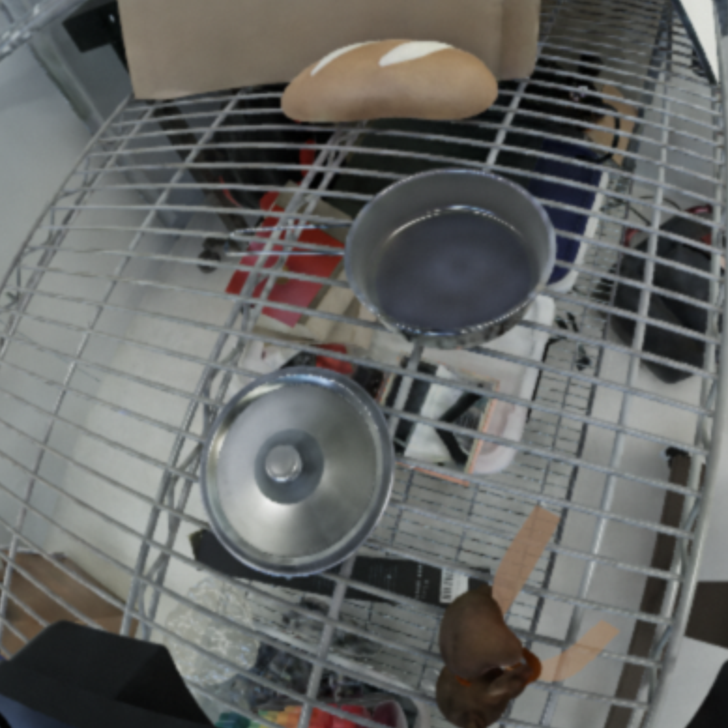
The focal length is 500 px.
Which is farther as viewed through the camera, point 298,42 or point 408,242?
point 298,42

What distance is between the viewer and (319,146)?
0.317 m

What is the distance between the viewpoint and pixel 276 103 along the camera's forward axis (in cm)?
60.4

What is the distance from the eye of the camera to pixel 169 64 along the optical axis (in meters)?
0.378

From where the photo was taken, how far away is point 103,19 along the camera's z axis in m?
0.531

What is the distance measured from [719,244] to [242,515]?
30.5 cm

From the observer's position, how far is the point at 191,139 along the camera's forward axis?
2.598ft

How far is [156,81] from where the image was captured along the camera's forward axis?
39.3 cm

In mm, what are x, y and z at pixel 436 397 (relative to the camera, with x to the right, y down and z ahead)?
(89, 41, 603)

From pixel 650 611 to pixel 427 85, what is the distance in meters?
0.802

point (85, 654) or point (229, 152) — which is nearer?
point (85, 654)

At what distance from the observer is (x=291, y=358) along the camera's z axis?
63.6 cm

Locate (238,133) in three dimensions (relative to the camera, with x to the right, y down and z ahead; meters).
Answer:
(-0.207, -0.358, 0.716)

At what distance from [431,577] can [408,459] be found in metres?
0.477

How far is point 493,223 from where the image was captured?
25.6 centimetres

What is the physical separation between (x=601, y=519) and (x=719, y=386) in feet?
0.286

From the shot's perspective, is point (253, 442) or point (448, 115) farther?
point (448, 115)
